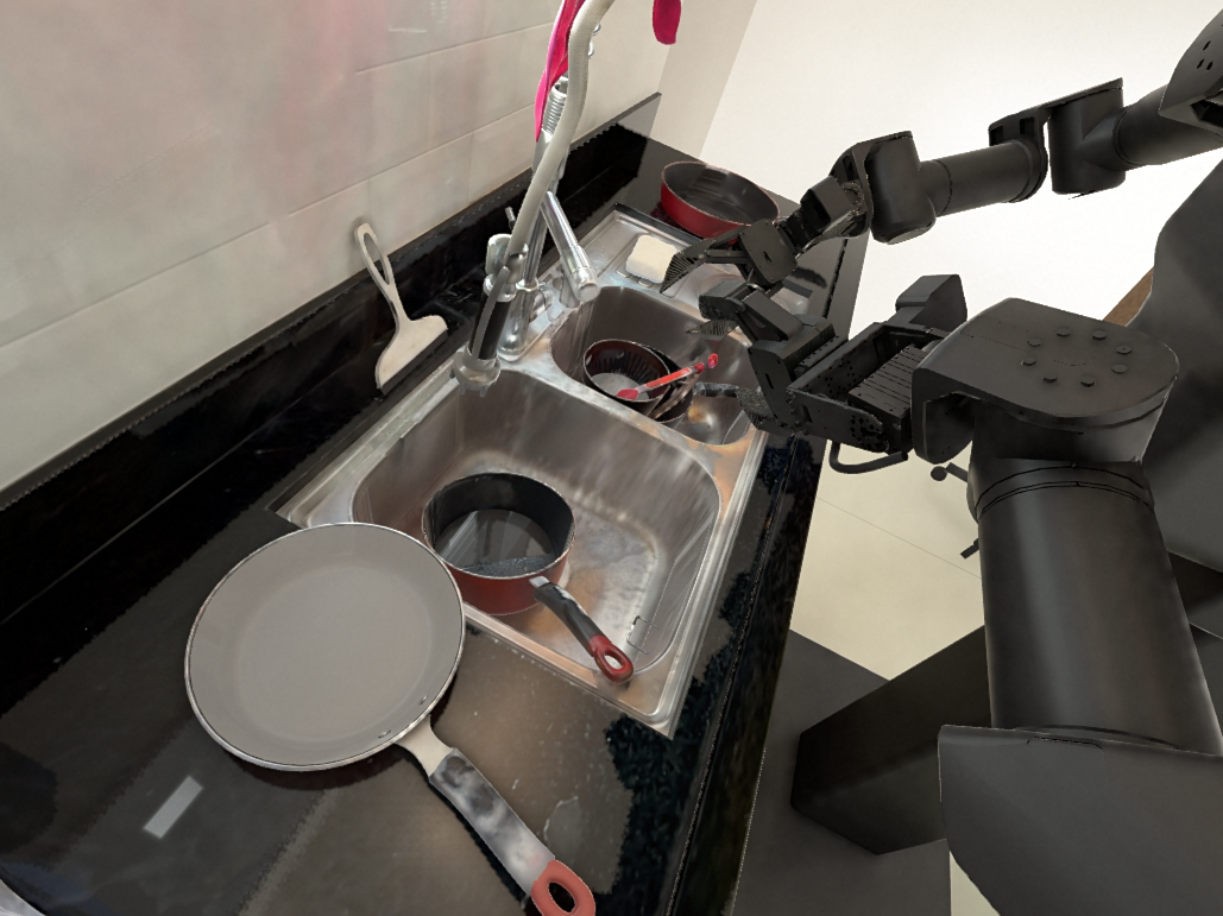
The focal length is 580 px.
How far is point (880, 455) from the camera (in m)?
2.316
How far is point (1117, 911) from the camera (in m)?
0.162
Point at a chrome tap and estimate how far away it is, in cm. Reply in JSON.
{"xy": [552, 140], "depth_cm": 40.5}
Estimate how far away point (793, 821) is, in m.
1.040
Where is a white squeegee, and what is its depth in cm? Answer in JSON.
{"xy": [407, 336], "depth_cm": 70.3}
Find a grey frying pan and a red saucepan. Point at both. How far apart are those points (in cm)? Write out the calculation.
Grey frying pan: pixel (352, 676), depth ≈ 47.5 cm
Red saucepan: pixel (493, 513), depth ≈ 83.5 cm
Difference across the image ≈ 10.5 cm
Depth difference = 83.5 - 47.5 = 36.0 cm
Straight-line distance = √(difference across the image² + depth difference²) = √(10.5² + 36.0²) = 37.5 cm
